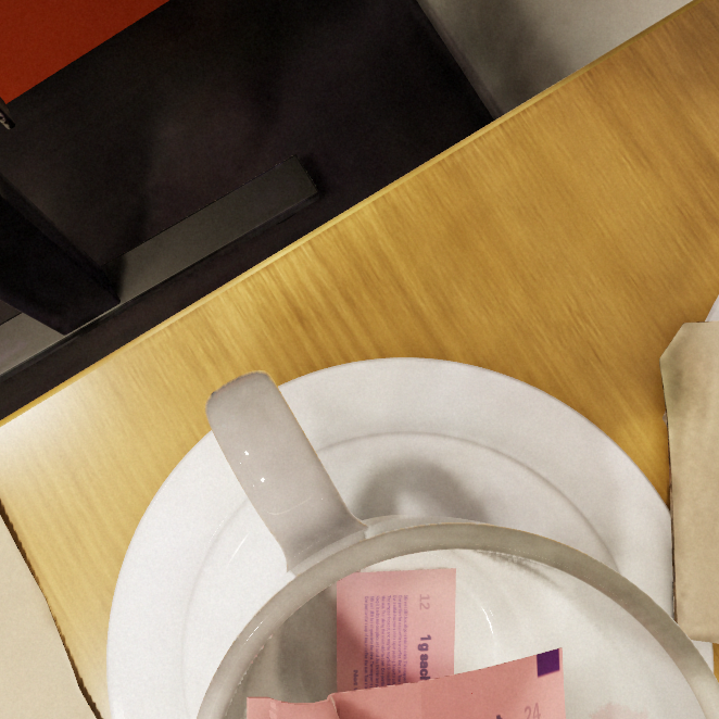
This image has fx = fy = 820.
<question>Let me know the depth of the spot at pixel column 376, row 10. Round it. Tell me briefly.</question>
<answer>About 113 centimeters.</answer>
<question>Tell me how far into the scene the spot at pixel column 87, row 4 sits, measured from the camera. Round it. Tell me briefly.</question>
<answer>That's 111 centimeters.</answer>
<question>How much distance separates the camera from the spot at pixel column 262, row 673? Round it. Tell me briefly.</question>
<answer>Looks like 20 centimeters.</answer>
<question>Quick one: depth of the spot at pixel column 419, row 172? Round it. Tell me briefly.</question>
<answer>Around 28 centimeters.</answer>
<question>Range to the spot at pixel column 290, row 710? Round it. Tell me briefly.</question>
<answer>About 10 centimeters from the camera.</answer>
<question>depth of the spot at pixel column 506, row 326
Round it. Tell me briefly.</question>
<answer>Around 27 centimeters.</answer>
